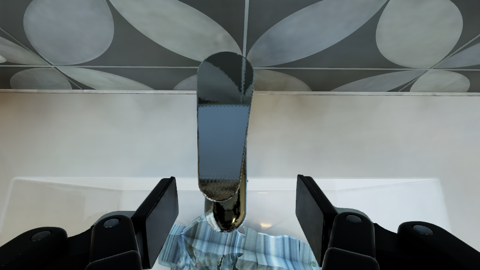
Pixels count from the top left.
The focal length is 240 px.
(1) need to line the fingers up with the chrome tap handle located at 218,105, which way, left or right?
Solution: left
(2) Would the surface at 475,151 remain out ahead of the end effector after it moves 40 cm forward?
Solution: Nope.
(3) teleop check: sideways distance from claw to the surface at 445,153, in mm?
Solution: right 281
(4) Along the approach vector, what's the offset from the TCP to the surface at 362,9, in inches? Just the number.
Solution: 3.9
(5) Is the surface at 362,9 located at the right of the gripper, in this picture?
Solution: Yep.
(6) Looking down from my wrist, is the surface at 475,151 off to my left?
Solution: Nope.
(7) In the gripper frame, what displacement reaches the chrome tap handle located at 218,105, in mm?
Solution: left 14; up 40; forward 60
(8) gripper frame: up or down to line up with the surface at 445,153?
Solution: down
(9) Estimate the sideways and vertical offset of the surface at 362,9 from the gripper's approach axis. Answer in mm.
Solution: right 103; up 115
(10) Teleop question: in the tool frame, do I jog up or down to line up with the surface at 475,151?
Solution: down
